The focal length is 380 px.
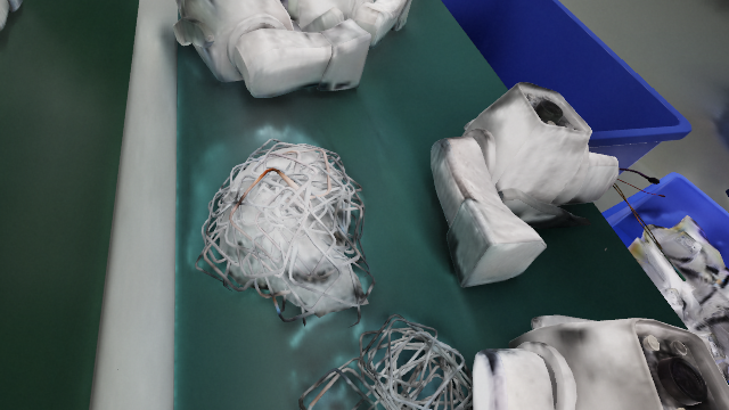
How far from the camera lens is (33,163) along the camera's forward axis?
1.078 ft

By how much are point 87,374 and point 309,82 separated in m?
0.320

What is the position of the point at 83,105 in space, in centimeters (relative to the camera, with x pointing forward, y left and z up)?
(37.8, 28.2, 10.0)

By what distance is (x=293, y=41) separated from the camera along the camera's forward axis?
379mm

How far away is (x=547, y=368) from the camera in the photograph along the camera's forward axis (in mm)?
237

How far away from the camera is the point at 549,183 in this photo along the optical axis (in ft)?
1.108

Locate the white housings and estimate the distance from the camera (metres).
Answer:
(219,27), 0.370 metres

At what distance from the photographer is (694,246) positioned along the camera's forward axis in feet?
3.541

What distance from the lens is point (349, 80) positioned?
17.21 inches

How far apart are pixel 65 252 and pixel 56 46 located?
0.926ft

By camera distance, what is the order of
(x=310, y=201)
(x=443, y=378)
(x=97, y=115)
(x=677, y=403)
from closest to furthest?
(x=677, y=403) → (x=443, y=378) → (x=310, y=201) → (x=97, y=115)

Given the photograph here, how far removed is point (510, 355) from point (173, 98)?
1.304 feet

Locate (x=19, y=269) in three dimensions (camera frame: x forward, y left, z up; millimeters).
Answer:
(274, 251, -47)

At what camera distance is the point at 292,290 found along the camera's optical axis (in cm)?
28.5

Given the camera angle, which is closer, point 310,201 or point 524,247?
point 524,247

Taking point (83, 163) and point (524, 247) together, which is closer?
point (524, 247)

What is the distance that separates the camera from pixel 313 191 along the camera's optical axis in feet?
1.061

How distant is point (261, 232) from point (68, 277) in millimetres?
141
